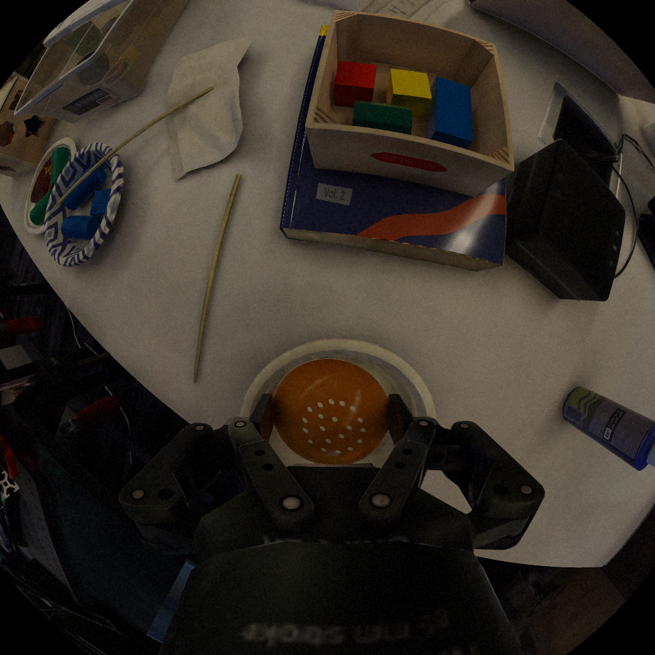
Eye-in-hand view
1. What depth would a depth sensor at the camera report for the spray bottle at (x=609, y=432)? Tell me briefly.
16.6 cm.
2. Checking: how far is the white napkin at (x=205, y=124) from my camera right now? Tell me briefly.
About 21.4 cm.
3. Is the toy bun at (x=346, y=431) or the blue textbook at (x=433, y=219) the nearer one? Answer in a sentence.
The toy bun is closer.
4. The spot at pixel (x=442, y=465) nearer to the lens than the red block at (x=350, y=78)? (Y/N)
Y
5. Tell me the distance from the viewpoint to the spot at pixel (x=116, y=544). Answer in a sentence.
It's roughly 13.5 cm from the lens.
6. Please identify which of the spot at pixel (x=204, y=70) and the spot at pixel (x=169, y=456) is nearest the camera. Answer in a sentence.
The spot at pixel (x=169, y=456) is closer to the camera.
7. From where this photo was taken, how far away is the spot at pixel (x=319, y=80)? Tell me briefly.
Looks like 12.5 cm.
